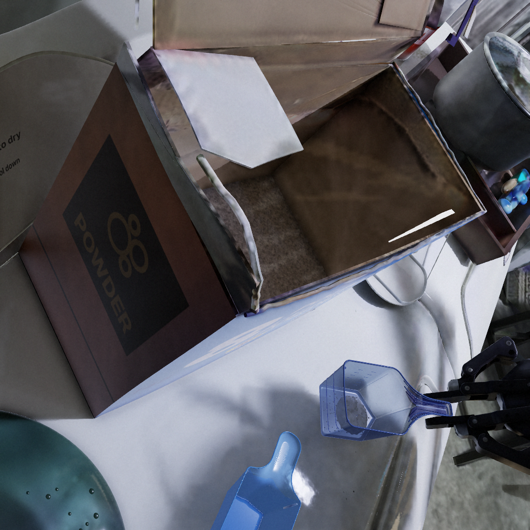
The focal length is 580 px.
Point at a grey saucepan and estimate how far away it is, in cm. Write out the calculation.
Pixel: (468, 89)
Endpoints: (453, 67), (511, 168)
Apparent size = √((511 − 453)² + (168 − 67)²) = 116 px
Actual size ≈ 18.4 cm
Distance from the camera = focal length × actual size / apparent size = 580 × 18.4 / 116 = 92.0 cm
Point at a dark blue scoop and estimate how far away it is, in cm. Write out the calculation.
Pixel: (369, 413)
Endpoints: (319, 395), (452, 413)
Apparent size = √((452 − 319)² + (413 − 395)²) = 134 px
Actual size ≈ 13.5 cm
Distance from the camera = focal length × actual size / apparent size = 580 × 13.5 / 134 = 58.4 cm
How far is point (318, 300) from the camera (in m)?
0.466
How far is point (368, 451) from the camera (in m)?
0.624
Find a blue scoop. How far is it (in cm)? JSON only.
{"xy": [263, 488], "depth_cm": 51.4}
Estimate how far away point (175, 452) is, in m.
0.510
